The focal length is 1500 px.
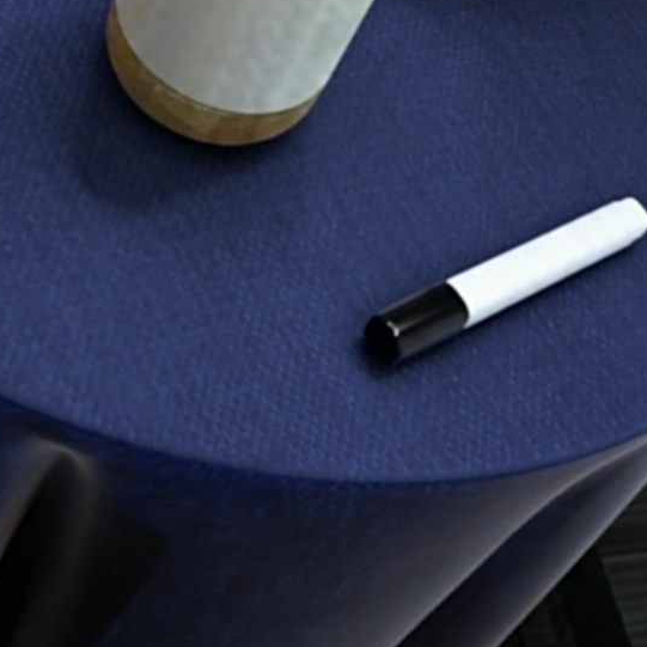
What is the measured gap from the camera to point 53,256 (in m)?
0.51

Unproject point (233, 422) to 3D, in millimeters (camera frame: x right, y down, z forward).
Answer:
(-30, 33, 505)

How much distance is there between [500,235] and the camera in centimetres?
58.9

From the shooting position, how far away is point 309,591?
57.6cm

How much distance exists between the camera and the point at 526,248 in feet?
1.86

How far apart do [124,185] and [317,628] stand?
0.645 ft

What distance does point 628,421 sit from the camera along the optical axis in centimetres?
56.4

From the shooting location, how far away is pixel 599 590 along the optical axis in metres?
1.32

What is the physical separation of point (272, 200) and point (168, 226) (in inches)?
1.75

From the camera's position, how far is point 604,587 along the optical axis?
4.347 feet

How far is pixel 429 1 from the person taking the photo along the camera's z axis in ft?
2.11

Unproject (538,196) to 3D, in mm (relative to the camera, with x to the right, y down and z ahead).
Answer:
(88, -52, 607)
